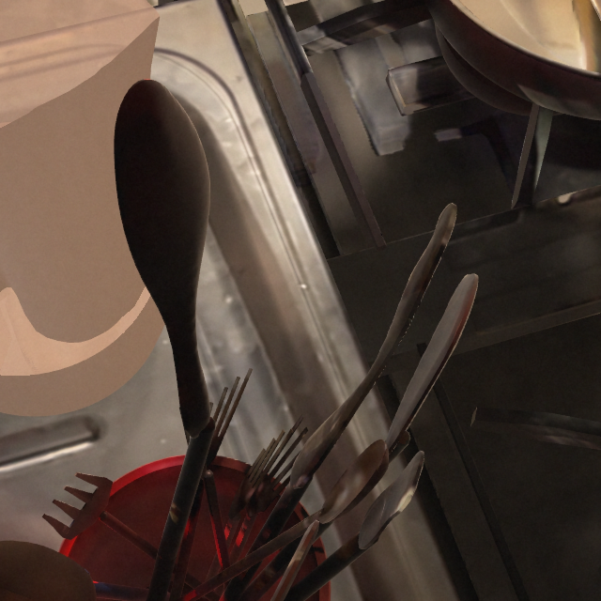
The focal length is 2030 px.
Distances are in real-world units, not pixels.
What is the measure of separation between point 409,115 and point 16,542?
2.092 feet

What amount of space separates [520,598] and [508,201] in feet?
1.013

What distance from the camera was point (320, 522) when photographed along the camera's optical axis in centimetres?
72.2

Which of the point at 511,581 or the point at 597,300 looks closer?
the point at 511,581

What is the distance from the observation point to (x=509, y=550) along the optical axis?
1.018 metres

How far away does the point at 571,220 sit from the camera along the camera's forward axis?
3.628 feet

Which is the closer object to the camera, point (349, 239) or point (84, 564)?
point (84, 564)

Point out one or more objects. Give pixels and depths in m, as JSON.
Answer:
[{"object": "black serving spoon", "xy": [142, 143], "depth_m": 0.623}, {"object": "dark utensil", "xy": [408, 482], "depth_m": 0.650}, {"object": "fork", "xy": [262, 500], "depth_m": 0.778}]

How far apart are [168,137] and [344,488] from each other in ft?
0.528

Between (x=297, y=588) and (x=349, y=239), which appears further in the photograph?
(x=349, y=239)

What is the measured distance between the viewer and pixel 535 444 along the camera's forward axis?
1.166 m

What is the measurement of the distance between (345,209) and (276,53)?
0.385ft

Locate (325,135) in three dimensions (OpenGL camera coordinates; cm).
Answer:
(1.4, 9.1, -111.8)

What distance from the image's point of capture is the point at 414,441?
1.174 m

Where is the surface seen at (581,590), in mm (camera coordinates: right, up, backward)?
(156, -161, -1129)

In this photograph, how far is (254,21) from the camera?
1.277 meters

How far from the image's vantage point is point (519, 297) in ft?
3.550

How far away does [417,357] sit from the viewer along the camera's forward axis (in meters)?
1.067
